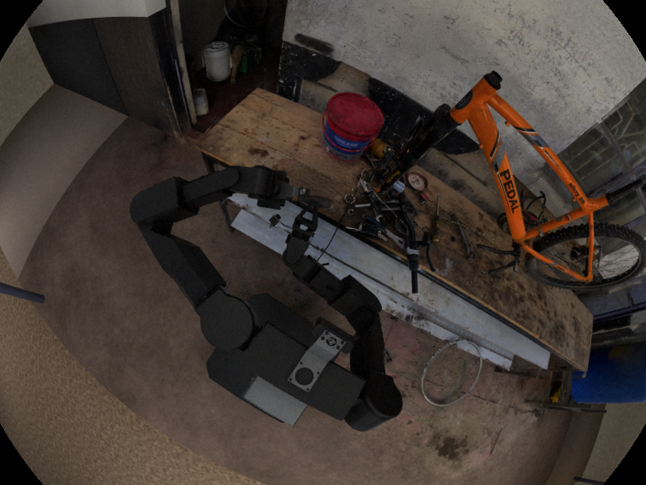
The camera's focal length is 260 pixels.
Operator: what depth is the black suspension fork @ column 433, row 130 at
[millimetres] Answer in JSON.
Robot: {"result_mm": 506}
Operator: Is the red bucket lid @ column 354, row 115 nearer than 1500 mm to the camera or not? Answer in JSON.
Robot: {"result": true}
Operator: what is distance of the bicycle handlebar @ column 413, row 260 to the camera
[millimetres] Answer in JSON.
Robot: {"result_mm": 848}
